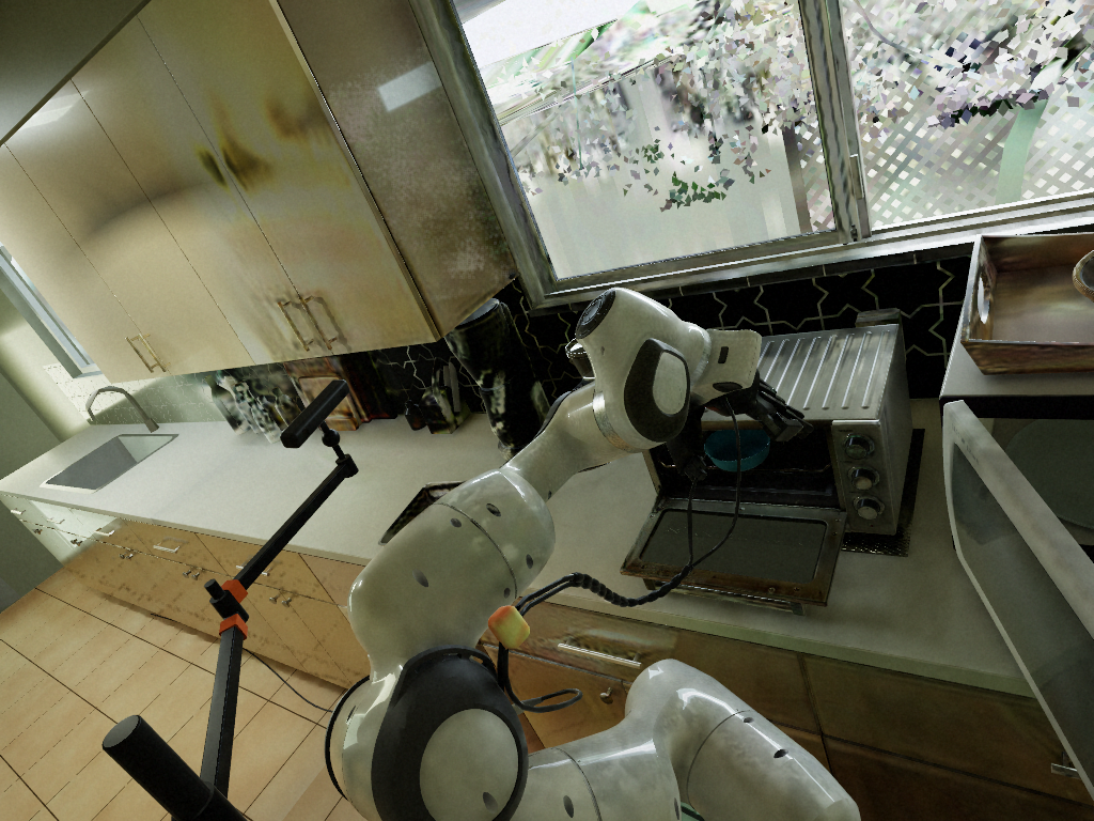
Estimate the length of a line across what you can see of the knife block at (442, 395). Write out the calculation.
True span ≈ 13.9 cm
Edge pixels: (418, 404), (458, 390)
Span in pixels = sqrt((458 - 418)^2 + (404 - 390)^2) = 42 px
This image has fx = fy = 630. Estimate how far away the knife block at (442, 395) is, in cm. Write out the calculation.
Depth = focal length * true span / span in pixels = 630 * 13.9 / 42 = 208.5 cm
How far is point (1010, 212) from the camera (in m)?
1.165
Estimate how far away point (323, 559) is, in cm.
175.9
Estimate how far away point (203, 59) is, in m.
1.282
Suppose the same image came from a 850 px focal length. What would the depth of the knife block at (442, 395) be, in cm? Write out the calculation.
Depth = focal length * true span / span in pixels = 850 * 13.9 / 42 = 281.3 cm
